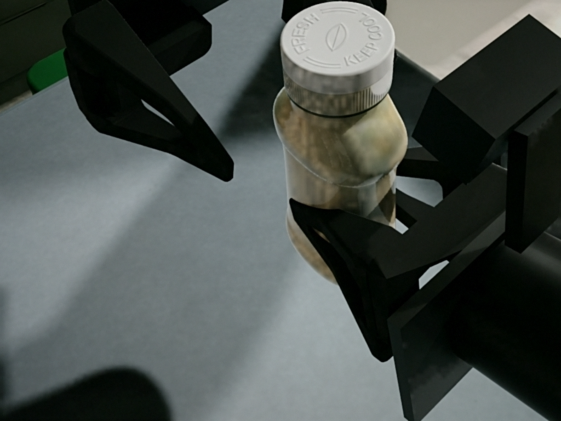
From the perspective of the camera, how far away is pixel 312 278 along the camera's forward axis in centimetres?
45.1

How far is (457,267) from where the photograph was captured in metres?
0.221

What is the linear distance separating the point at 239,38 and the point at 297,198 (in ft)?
1.129

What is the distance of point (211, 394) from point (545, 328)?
250 mm

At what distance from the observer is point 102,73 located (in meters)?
0.254

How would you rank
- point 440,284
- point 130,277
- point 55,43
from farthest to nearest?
1. point 55,43
2. point 130,277
3. point 440,284

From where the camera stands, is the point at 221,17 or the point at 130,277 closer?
the point at 130,277

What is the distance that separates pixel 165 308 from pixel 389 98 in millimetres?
252

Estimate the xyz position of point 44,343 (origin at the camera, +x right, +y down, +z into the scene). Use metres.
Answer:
(-0.157, 0.089, 0.436)

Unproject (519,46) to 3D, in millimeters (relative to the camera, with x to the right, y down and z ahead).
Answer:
(67, -46, 184)

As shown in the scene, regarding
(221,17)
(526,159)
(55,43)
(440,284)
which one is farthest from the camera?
(55,43)

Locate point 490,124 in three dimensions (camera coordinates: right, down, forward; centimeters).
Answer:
(5.5, -2.2, 17.1)

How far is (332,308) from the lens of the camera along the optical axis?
436mm

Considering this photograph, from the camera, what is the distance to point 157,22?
30.4cm

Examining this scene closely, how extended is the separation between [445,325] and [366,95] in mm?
85

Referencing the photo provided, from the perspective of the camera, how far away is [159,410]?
40.5cm

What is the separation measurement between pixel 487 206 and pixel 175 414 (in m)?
0.250

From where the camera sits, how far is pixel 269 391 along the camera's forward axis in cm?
40.7

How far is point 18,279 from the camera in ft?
1.531

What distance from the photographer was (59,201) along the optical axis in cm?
50.5

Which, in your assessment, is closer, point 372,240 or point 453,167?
point 453,167

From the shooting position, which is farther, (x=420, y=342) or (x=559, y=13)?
(x=559, y=13)

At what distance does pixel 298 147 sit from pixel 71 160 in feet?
1.065
